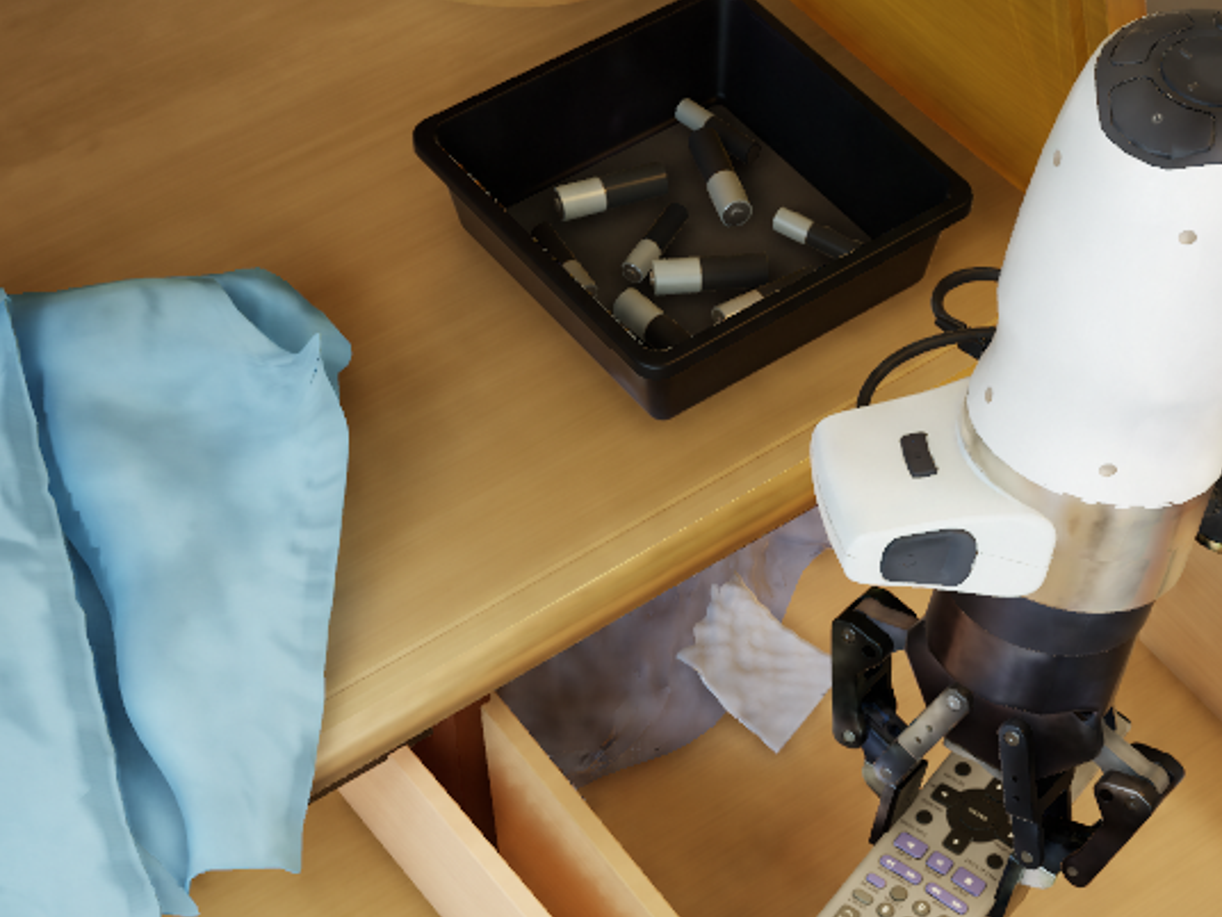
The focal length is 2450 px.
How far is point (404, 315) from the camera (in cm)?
102.6
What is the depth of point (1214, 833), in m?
1.112
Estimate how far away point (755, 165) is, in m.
1.081
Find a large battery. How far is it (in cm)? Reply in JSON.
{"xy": [753, 265], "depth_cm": 102.8}
